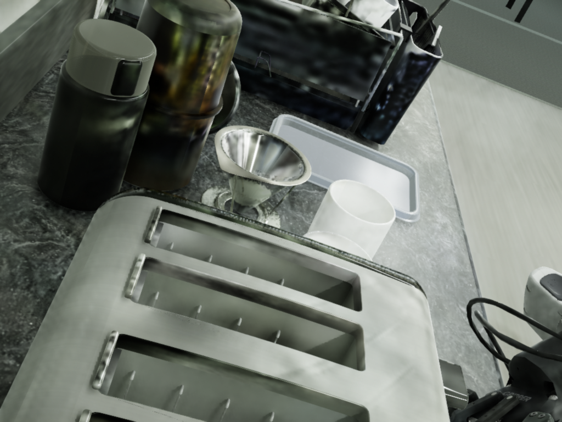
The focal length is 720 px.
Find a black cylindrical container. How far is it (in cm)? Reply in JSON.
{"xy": [96, 129], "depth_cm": 66.7}
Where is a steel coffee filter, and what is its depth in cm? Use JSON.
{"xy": [251, 162], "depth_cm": 82.4}
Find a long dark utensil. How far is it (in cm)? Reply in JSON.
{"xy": [436, 13], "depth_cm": 115.6}
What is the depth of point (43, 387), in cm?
32.8
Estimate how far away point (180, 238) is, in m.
0.470
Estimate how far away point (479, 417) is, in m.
0.559
